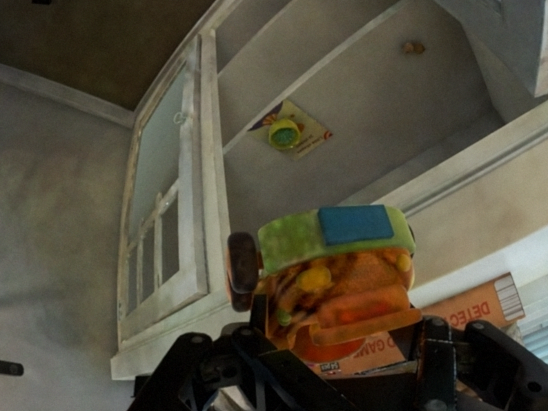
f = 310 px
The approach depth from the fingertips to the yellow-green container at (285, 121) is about 40.9 cm.
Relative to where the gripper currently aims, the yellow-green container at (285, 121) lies 0.8 cm to the left and 15.8 cm up.
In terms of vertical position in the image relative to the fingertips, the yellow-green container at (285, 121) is further up.
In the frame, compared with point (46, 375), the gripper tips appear higher.
